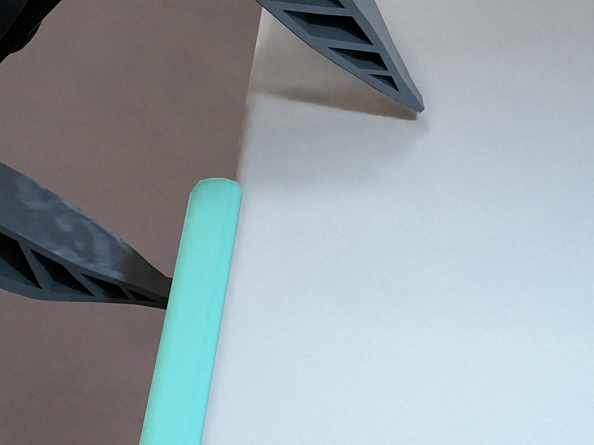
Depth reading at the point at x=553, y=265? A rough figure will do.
40 centimetres

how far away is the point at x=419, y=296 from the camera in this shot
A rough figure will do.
39 centimetres

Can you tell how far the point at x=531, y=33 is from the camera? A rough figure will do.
47 centimetres

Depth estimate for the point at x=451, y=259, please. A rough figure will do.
40 centimetres

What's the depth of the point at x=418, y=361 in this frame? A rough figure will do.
38 centimetres

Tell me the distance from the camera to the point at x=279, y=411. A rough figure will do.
37 centimetres

